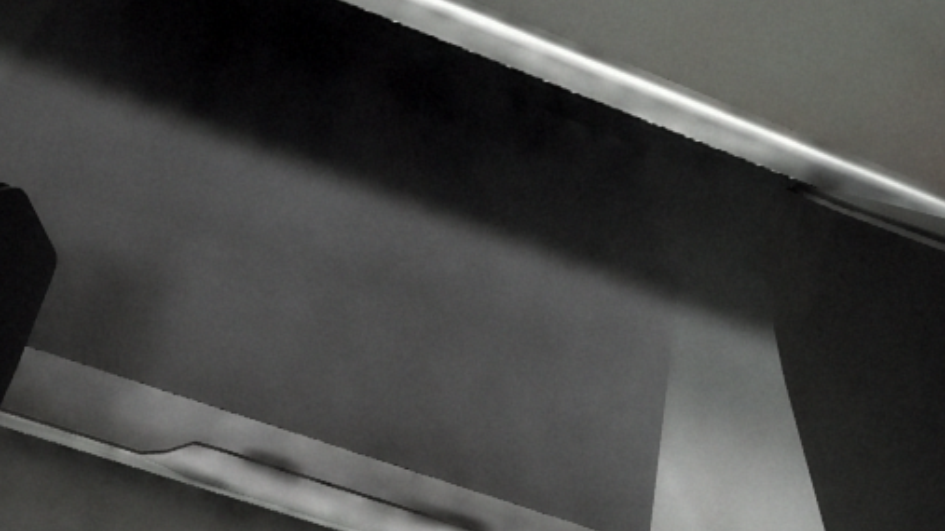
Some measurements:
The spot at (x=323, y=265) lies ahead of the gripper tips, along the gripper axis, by 3 cm.
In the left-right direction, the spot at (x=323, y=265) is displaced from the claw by 2 cm to the left.
